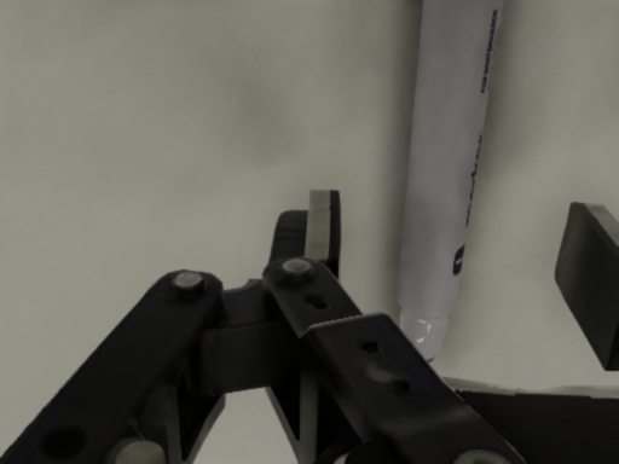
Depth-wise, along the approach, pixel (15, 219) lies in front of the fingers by 2.0 cm.
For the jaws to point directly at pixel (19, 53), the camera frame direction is up.
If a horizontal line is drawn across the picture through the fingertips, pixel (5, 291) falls below it.
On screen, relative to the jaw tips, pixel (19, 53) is higher.
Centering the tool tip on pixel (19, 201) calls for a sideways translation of 11.5 cm to the left.
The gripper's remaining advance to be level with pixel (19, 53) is 2.0 cm.
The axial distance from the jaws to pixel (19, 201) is 2.0 cm.
